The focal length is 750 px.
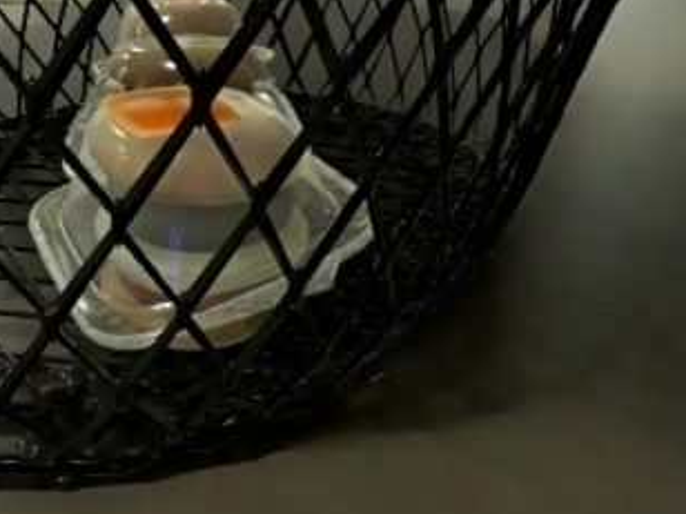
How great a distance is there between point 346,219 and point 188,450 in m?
0.032

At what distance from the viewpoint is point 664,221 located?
149mm

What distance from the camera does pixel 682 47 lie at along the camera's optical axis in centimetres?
30.5

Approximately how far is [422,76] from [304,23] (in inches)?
3.64

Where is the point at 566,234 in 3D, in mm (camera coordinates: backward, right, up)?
(-140, 39, 4)

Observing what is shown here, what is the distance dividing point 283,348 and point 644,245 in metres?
0.075

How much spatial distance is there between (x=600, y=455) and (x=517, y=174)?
0.109 feet

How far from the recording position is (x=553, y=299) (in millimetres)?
119

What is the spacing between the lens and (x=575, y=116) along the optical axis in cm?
20.9

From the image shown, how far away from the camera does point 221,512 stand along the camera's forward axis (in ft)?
0.243

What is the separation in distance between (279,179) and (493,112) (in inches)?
6.30

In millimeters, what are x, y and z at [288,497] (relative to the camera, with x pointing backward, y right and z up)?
(-77, -6, -24)

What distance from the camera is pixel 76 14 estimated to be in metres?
0.304

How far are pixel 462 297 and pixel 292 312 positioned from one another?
0.028 metres

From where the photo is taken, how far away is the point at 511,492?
8.1cm

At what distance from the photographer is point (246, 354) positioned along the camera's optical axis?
0.226 feet

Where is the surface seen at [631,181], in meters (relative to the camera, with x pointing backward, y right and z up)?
(-0.168, 0.060, 0.016)

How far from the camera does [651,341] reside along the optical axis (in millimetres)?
111
